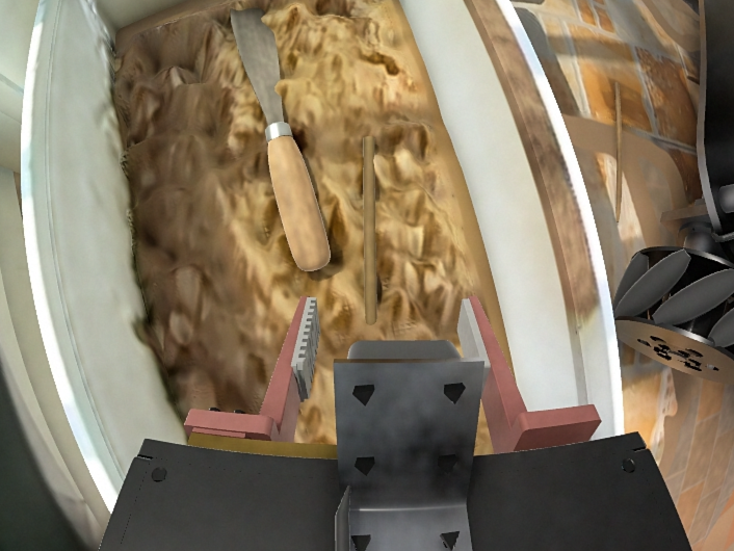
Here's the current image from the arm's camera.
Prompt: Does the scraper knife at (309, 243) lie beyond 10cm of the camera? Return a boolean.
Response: true

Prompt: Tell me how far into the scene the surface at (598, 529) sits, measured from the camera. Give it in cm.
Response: The surface at (598, 529) sits about 6.0cm away.

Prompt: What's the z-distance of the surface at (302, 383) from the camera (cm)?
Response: Depth: 13.0cm.

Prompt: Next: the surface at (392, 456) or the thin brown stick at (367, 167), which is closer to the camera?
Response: The surface at (392, 456), I think.

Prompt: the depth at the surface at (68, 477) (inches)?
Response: 7.7in or so.

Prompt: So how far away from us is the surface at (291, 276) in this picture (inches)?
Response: Estimated at 8.1in.

